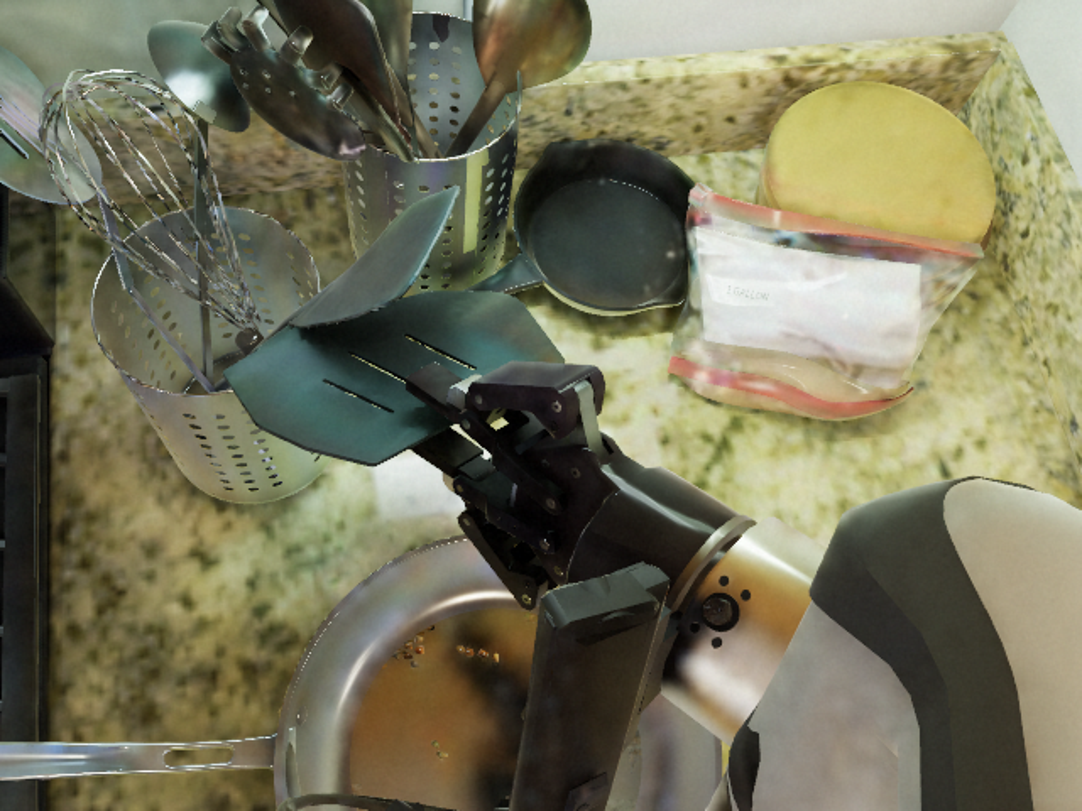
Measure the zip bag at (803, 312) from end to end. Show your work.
True size ~ 17.4 cm
Opposite edges: (688, 287), (926, 339)
Apparent size = sqrt((926 - 688)**2 + (339 - 287)**2) = 244 px
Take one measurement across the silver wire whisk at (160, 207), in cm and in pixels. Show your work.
True size ~ 7.0 cm
Opposite edges: (118, 250), (211, 157)
Apparent size = sqrt((211 - 118)**2 + (250 - 157)**2) = 132 px
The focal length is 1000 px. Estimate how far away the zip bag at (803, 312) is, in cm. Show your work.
Depth = focal length * true size / apparent size = 1000 * 17.4 / 244 = 71.3 cm
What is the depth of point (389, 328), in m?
0.561
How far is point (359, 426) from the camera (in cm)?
48.3
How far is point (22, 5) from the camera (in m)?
0.624
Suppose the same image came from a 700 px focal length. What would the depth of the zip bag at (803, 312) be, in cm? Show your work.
Depth = focal length * true size / apparent size = 700 * 17.4 / 244 = 49.9 cm
